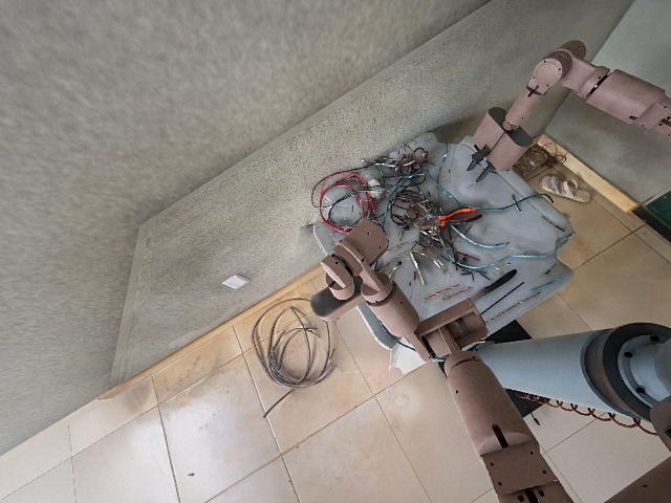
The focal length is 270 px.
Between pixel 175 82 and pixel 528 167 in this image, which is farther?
pixel 528 167

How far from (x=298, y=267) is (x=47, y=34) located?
115.6 centimetres

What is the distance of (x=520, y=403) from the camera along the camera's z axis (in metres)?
1.21

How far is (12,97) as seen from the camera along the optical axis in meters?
0.43

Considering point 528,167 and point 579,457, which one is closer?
point 579,457

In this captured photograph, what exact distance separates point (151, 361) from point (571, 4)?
2.32m

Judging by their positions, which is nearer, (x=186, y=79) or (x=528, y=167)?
(x=186, y=79)

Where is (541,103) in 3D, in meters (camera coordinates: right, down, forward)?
(1.016, -0.732, 1.348)

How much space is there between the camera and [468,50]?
0.83m

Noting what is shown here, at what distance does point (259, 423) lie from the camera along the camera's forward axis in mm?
1397

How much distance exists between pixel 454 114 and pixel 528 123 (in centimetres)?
71.9

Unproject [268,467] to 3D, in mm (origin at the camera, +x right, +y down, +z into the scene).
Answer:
(-322, 1046, 1321)

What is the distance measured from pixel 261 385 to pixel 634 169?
7.148ft

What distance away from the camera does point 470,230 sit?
0.87 meters

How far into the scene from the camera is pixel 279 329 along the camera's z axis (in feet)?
5.11

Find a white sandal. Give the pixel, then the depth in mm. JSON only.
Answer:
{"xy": [548, 187], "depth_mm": 1583}

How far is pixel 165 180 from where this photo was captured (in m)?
0.67

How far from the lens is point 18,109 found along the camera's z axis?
1.446ft
